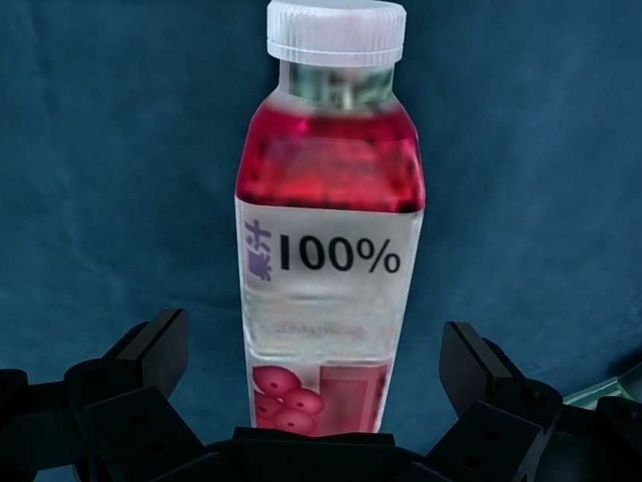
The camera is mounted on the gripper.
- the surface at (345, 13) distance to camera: 4.1 inches
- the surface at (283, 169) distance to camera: 4.7 inches
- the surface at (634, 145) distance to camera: 6.7 inches
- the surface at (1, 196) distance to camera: 7.4 inches
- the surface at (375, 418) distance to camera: 7.1 inches
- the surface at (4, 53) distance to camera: 6.1 inches
